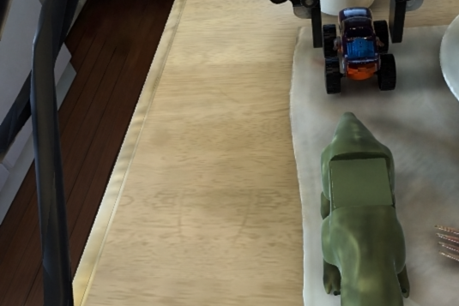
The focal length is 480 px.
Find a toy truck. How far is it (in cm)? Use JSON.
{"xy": [372, 38], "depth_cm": 34.5}
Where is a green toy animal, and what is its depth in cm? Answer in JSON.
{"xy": [348, 185], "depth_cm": 25.6}
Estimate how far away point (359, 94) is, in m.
0.369
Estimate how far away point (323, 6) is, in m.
0.436
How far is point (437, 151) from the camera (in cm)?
32.5
